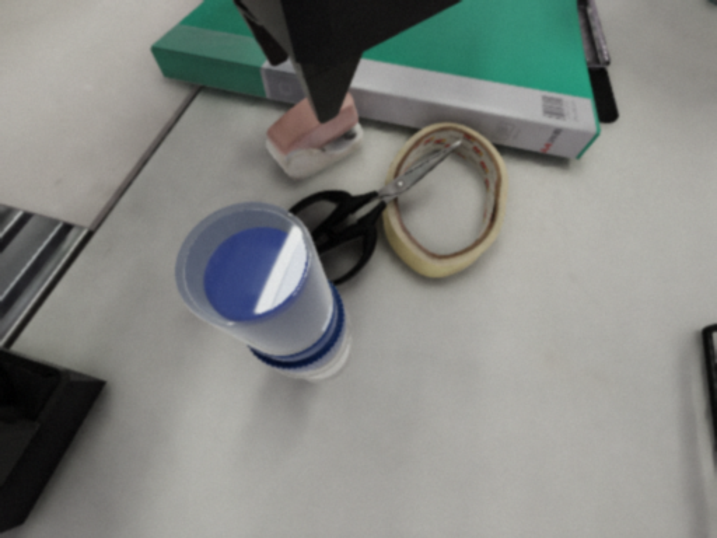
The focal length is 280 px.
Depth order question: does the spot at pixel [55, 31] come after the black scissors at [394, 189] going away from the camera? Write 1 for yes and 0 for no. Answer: 1
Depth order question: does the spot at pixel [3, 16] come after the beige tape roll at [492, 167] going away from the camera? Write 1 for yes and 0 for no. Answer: 1
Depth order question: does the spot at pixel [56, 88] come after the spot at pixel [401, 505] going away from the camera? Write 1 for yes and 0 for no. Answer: 1
